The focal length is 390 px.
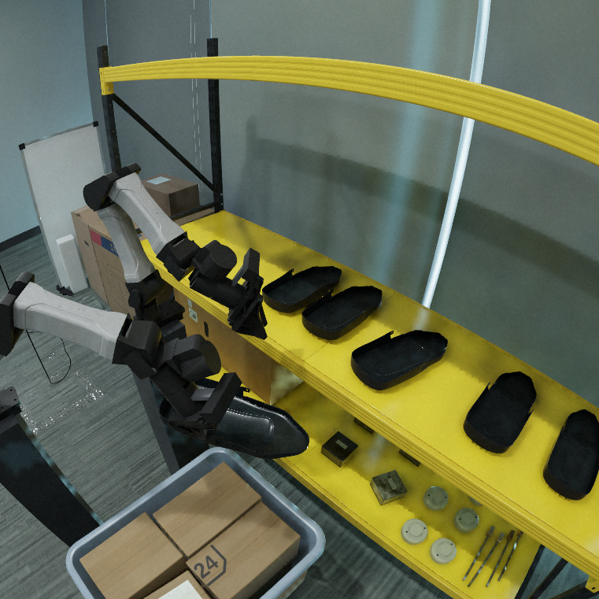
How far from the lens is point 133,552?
75.5 centimetres

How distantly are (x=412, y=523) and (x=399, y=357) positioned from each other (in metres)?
0.597

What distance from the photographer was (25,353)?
2.004 meters

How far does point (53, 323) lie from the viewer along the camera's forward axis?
1.721 feet

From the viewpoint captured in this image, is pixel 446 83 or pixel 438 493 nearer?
pixel 446 83

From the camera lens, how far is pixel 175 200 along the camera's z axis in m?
1.987

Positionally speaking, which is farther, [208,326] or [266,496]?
[208,326]

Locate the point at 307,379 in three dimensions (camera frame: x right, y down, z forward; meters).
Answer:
(0.021, 0.209, 1.014)

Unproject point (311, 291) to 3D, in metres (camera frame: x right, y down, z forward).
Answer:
(0.038, -0.026, 1.275)

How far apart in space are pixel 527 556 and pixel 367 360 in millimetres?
975

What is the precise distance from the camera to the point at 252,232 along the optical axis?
1.624m

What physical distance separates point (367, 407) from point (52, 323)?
69.7 centimetres

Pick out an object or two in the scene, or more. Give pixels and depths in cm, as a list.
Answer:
- housing [576, 440]: 81.9 cm

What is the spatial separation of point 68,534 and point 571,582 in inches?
76.82

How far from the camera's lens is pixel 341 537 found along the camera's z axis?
4.294ft

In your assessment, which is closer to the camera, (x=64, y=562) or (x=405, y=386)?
(x=405, y=386)

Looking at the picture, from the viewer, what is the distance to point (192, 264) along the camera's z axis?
769mm

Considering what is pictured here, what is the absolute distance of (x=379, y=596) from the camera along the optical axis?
111.0 cm
